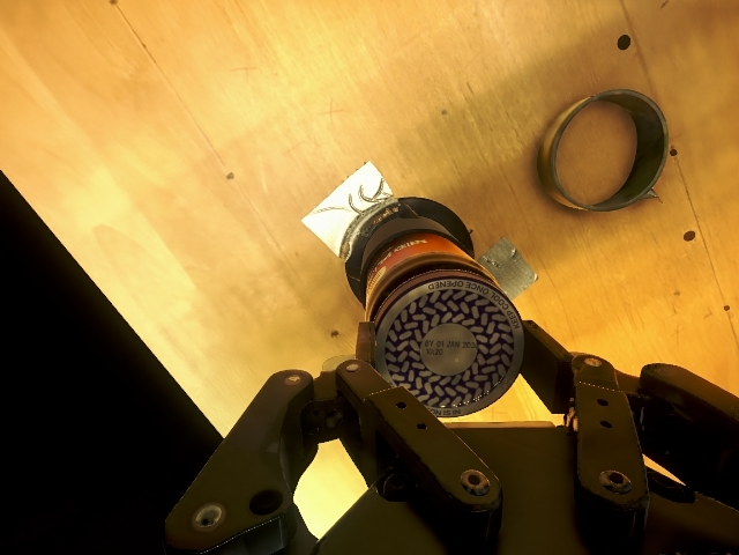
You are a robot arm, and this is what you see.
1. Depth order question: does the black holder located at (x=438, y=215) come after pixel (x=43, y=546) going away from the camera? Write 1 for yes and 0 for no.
0
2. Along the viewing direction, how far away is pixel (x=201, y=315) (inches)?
around 12.4 inches
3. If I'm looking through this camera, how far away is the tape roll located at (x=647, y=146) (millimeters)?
around 270 millimeters
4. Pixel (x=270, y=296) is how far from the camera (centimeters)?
around 31.2 centimeters
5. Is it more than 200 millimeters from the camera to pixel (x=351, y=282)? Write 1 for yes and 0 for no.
1
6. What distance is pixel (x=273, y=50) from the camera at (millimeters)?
around 261 millimeters
